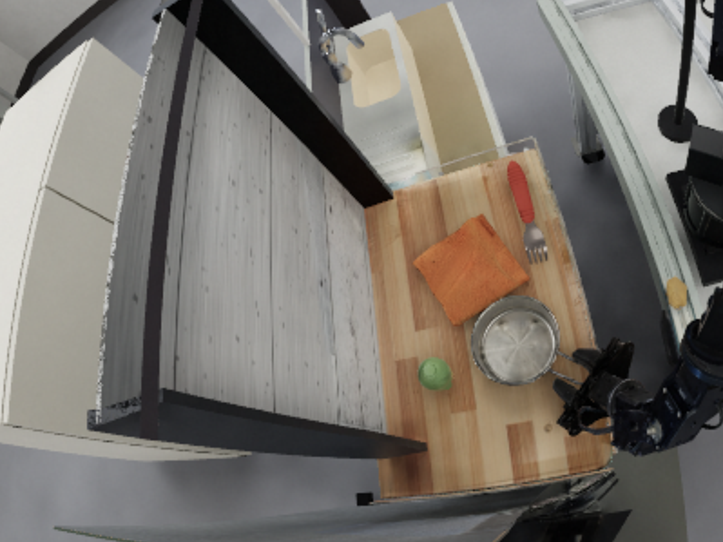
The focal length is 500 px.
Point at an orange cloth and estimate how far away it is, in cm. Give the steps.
Location: (448, 271)
Endpoints: (433, 293), (505, 245)
Size in the image = sqrt((505 - 433)^2 + (293 - 245)^2) = 87 px
Physical size: about 10.2 cm
Depth = focal length * physical size / size in the image = 500 * 10.2 / 87 = 58.6 cm
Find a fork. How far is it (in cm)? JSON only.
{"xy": [528, 212], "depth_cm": 54.8}
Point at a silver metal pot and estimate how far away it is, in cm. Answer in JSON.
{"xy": [530, 327], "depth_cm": 51.6}
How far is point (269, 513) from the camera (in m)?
1.149
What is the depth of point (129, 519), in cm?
135.4
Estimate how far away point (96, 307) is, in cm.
86.9
